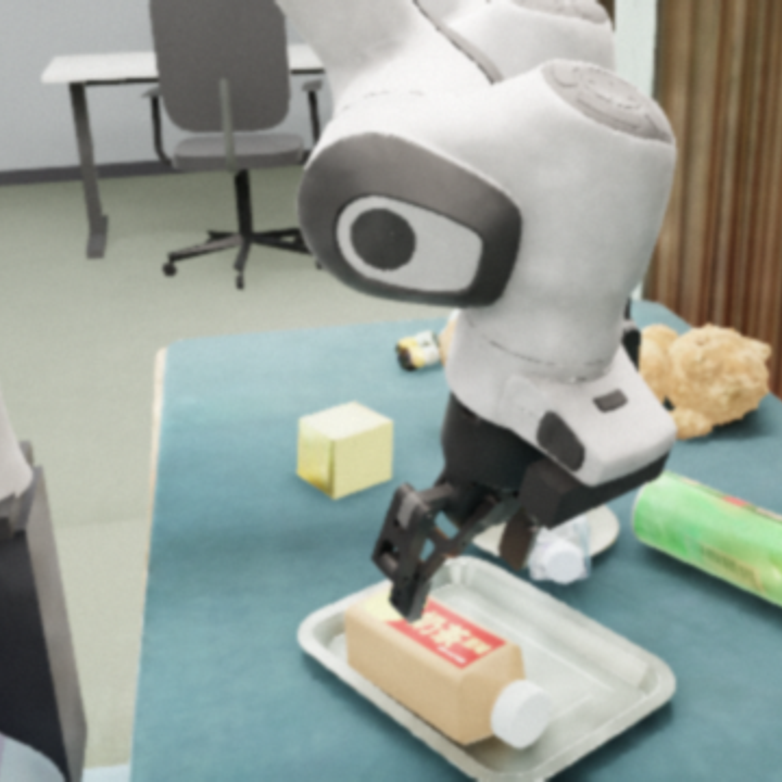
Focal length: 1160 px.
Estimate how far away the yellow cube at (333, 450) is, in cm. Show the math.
Real span ≈ 9.2 cm
Opposite edges: (297, 450), (391, 450)
Span in pixels = 391 - 297 = 94 px
Distance from the camera = focal length × real span / span in pixels = 1160 × 9.2 / 94 = 113.5 cm
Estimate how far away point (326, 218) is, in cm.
55.0
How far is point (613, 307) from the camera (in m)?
0.581
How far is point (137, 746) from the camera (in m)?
0.767
